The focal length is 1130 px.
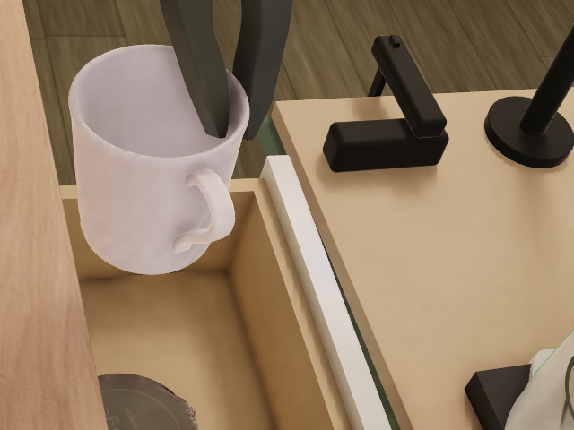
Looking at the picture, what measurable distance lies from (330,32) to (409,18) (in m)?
0.205

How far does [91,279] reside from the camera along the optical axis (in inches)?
32.98

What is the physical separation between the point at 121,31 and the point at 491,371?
151.3 cm

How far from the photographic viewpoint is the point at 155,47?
1.786 feet

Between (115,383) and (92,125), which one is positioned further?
(115,383)

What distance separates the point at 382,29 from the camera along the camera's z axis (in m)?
2.367

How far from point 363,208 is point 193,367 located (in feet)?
0.632

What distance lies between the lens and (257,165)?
6.590ft

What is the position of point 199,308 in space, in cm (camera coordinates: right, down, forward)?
(-6.5, 7.0, 84.5)

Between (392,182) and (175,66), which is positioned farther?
(392,182)

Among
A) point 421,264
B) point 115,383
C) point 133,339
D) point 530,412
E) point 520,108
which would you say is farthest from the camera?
point 520,108

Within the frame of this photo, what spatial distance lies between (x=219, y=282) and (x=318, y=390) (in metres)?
0.178

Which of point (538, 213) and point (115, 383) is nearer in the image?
point (115, 383)

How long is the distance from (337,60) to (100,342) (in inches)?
60.19

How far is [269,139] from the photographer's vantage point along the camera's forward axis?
956 mm

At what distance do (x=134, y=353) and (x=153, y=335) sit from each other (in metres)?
0.022

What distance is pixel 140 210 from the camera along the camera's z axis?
0.516 metres

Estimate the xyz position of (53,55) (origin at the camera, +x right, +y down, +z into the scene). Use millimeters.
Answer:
(-426, -292, 2065)

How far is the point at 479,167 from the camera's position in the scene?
3.150ft

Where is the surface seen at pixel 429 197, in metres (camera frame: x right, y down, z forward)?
(0.116, -0.014, 0.922)

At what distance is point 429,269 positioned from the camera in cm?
86.9

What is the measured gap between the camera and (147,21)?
219.5 cm

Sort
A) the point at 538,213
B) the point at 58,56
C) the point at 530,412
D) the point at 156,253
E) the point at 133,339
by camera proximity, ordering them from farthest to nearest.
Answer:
1. the point at 58,56
2. the point at 538,213
3. the point at 133,339
4. the point at 530,412
5. the point at 156,253
